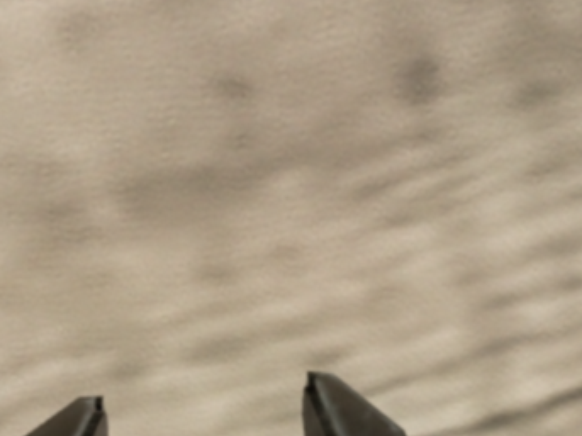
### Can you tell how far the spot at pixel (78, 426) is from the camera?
It's 3.3in away.

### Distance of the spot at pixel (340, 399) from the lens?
Estimated at 3.4in.

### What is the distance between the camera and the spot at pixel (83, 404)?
It's about 3.6in away.

